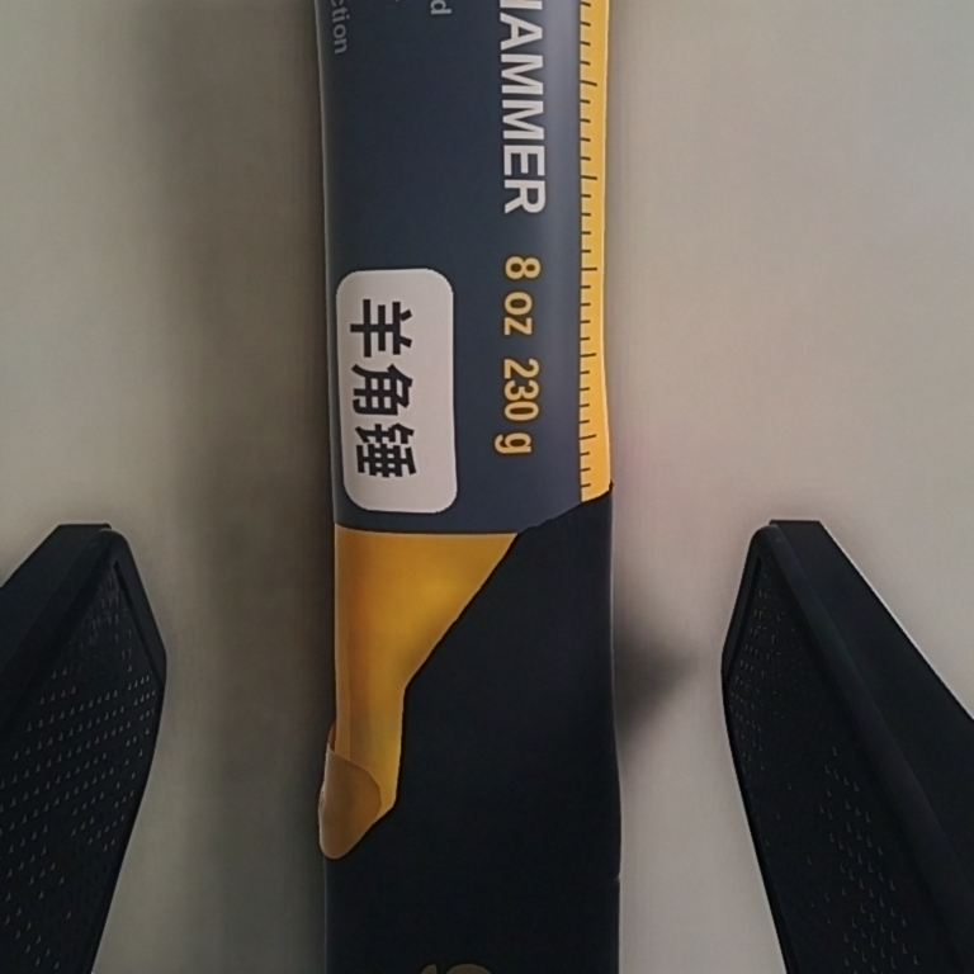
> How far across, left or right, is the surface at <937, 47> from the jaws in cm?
Right: 4.8 cm.
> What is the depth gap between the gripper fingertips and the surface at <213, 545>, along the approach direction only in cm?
About 1.1 cm.
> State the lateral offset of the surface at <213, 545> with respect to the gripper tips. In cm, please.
Left: 2.5 cm.
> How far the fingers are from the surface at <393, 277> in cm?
About 3.1 cm.
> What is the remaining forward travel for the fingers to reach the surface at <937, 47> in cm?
About 3.6 cm.
